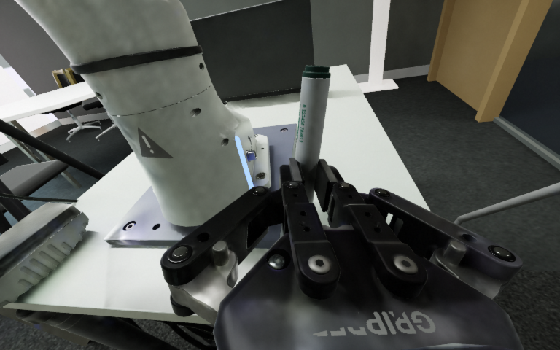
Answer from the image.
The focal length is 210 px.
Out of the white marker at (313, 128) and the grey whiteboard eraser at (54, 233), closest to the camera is the white marker.
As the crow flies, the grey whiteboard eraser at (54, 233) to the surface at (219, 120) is 27.1 centimetres.
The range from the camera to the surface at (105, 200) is 39.0 centimetres.
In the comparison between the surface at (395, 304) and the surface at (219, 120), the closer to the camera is the surface at (395, 304).
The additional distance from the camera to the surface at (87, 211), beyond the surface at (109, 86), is 19.7 centimetres.
